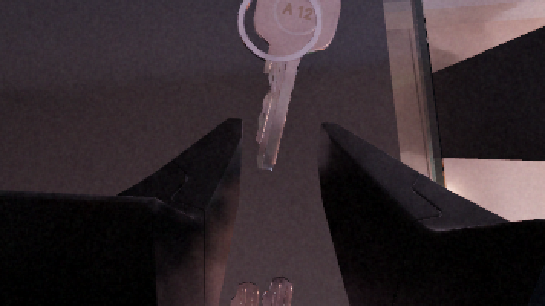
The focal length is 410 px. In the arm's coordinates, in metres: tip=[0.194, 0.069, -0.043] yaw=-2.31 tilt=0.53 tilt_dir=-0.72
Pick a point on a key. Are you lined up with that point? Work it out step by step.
Key: at (296, 34)
Where the gripper would land: (277, 140)
Gap right in the picture: about 0.004 m
Gap up in the picture: about 0.032 m
Picture right, in the arm's axes = (cos(yaw), sin(yaw)) = (cos(-2.31), sin(-2.31)) = (-0.674, -0.739)
Picture up, in the arm's axes = (-sin(yaw), cos(yaw)) = (0.739, -0.674)
Move = gap right * picture right + gap up * picture up = 0.004 * (-0.674, -0.739) + 0.032 * (0.739, -0.674) = (0.021, -0.025) m
Goal = tip + move = (0.194, 0.069) + (0.021, -0.025) = (0.215, 0.044) m
Length of the move = sqrt(0.021^2 + (-0.025)^2) = 0.033 m
Lined up (within 0.02 m)? 0.033 >= 0.02, so no
